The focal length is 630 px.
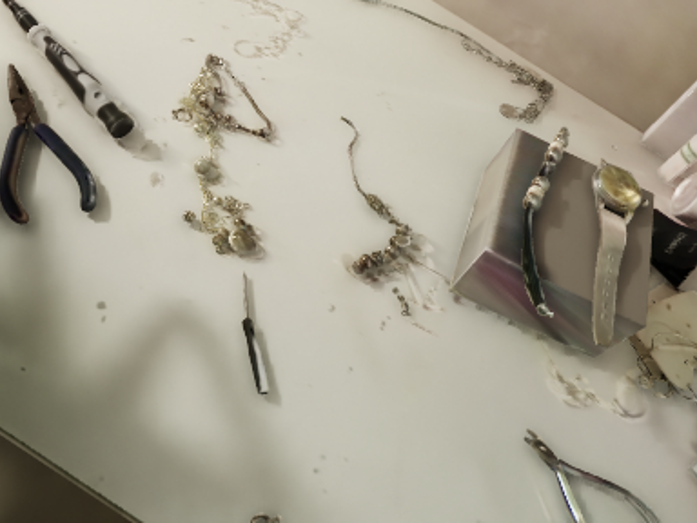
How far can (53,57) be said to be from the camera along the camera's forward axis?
1.420ft

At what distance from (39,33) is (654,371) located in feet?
1.635

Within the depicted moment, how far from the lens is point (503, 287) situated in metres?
0.422

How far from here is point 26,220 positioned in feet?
1.241

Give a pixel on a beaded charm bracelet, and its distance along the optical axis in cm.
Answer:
(532, 280), 39.1 cm

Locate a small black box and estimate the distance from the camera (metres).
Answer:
[670, 258], 0.506 metres

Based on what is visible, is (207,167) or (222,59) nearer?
(207,167)

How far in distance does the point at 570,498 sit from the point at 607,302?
0.124m

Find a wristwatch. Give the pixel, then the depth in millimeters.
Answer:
[619,186], 450 millimeters

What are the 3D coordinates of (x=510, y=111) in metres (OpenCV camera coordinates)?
(0.145, -0.134, 0.561)

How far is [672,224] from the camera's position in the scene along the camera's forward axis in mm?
539

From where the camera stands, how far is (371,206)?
1.500 ft

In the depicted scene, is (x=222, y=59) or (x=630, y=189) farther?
(x=222, y=59)

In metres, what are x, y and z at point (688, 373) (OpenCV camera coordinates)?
(0.248, 0.081, 0.456)

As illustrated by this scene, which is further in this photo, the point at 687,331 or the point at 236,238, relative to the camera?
the point at 687,331

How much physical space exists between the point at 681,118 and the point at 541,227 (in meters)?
0.240

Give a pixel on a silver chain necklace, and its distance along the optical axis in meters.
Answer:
[539, 82], 0.590 meters

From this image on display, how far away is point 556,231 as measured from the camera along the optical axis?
0.425m

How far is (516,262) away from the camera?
15.82 inches

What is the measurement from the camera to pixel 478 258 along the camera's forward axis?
1.337 ft

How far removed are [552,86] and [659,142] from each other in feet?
0.369
